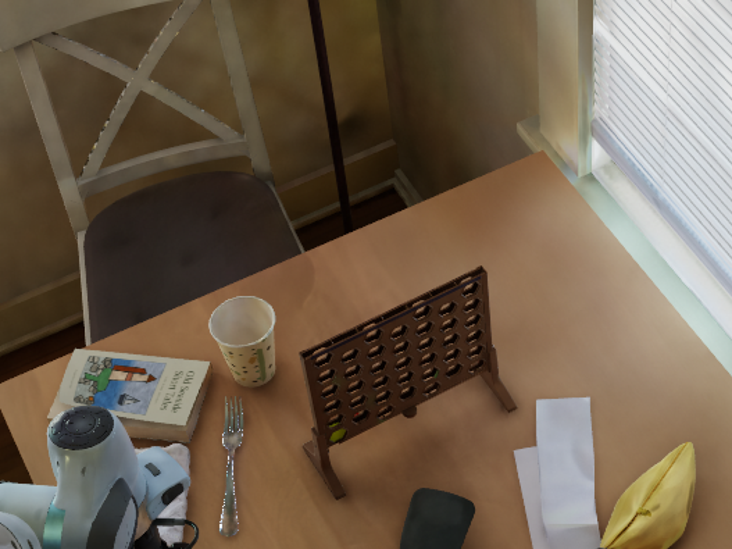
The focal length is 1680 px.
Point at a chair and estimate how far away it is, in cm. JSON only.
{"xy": [53, 17], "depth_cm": 270.8}
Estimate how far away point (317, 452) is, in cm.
217.7
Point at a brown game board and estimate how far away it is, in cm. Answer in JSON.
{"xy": [317, 406], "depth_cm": 210.2}
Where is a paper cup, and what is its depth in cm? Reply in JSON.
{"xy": [236, 317], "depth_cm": 229.8}
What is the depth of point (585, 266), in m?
2.42
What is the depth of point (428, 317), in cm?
210.0
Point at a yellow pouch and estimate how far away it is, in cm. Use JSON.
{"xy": [653, 517], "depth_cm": 206.6}
